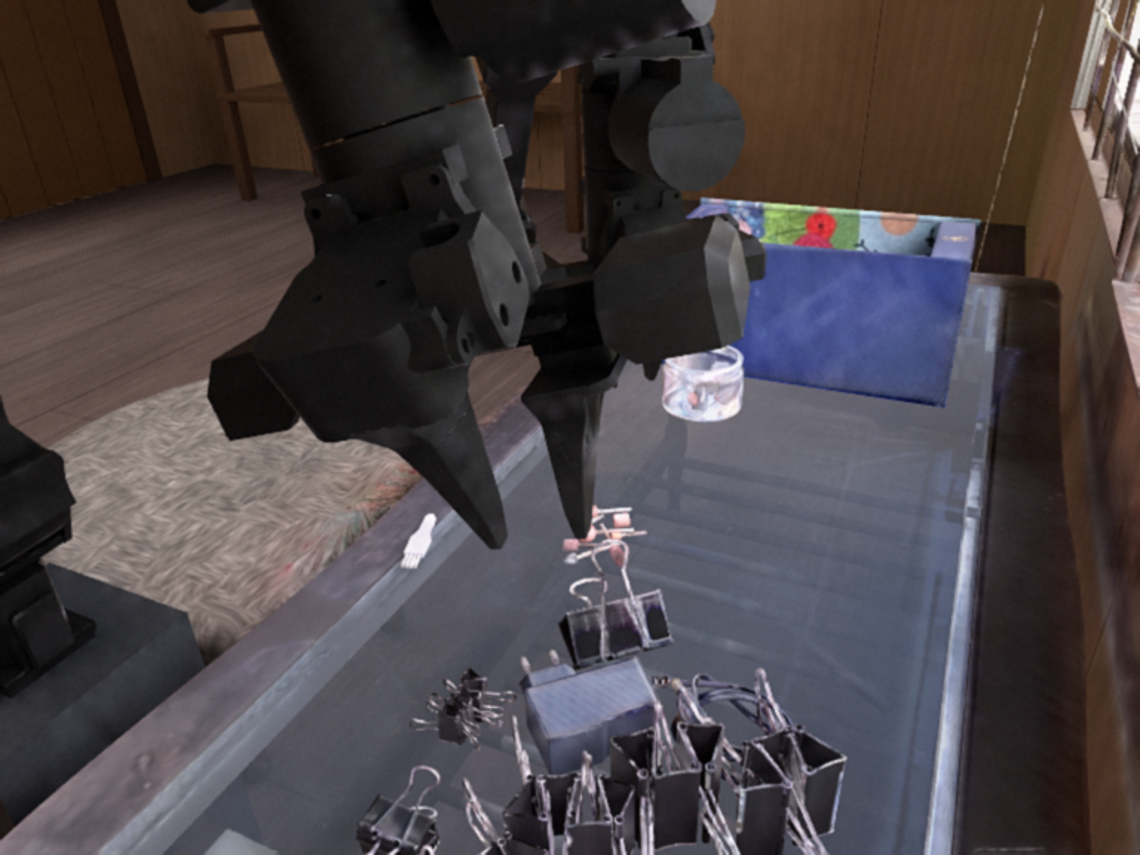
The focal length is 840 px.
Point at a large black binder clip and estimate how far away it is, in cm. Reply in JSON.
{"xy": [610, 619], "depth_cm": 51.0}
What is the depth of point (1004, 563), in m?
0.58
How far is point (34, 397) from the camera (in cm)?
183.1
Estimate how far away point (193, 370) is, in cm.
192.6
